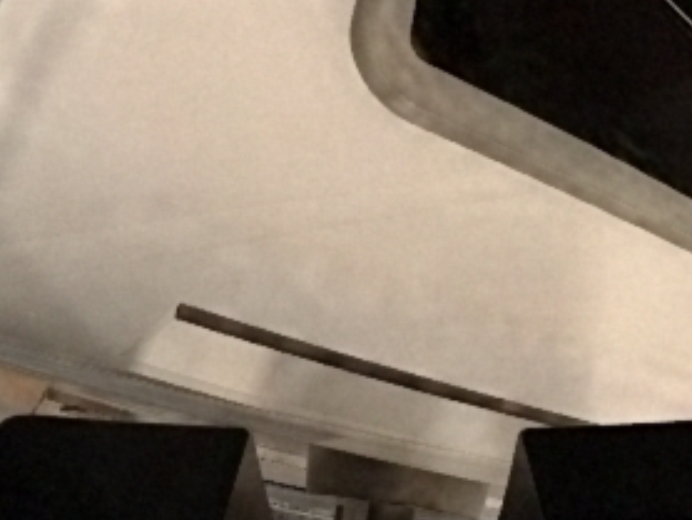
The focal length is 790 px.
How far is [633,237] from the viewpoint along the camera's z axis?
12.7cm

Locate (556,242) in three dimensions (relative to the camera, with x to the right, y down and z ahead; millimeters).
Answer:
(33, -3, 119)

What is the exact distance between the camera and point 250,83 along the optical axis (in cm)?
10.3

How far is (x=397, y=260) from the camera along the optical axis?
10.5 centimetres

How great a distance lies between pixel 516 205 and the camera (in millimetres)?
117

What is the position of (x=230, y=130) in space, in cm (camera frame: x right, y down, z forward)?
(-1.5, -1.7, 10.0)

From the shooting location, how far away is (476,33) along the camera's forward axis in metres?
0.12

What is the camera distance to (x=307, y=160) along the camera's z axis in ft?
0.34

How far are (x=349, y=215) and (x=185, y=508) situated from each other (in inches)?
2.51

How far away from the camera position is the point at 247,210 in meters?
0.10

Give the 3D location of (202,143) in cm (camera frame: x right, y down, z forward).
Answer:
(-1.8, -1.5, 9.7)

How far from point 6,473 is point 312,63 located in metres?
0.08

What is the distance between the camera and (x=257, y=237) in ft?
0.32

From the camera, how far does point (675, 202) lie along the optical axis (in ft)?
0.42
